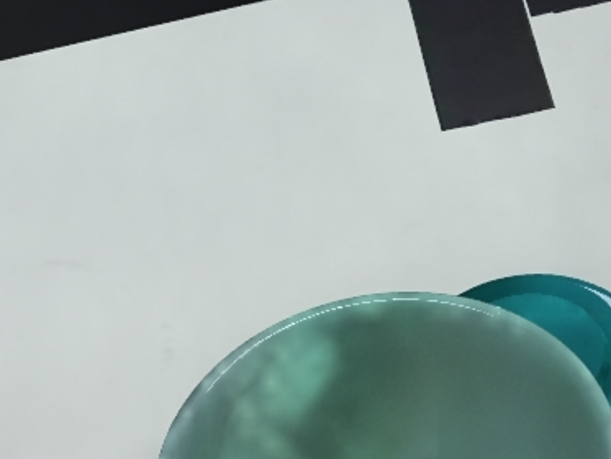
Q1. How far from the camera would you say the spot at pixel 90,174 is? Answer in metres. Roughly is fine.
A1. The spot at pixel 90,174 appears at a camera distance of 1.3 m.

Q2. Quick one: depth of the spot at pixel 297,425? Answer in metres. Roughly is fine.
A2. The scene depth at the spot at pixel 297,425 is 1.1 m.

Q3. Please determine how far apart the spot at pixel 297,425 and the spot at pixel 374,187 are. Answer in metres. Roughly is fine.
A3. The 3D distance between the spot at pixel 297,425 and the spot at pixel 374,187 comes to 0.2 m.

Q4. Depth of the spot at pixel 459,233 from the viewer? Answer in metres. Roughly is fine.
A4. From where the picture was taken, the spot at pixel 459,233 is about 1.2 m away.

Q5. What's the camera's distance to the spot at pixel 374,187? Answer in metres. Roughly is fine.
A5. The scene depth at the spot at pixel 374,187 is 1.3 m.

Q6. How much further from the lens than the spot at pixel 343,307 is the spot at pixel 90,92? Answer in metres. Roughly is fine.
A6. In this image, the spot at pixel 90,92 is behind the spot at pixel 343,307 by roughly 0.2 m.

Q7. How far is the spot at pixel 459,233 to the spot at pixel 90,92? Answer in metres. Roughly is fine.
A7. The distance from the spot at pixel 459,233 to the spot at pixel 90,92 is 0.2 m.

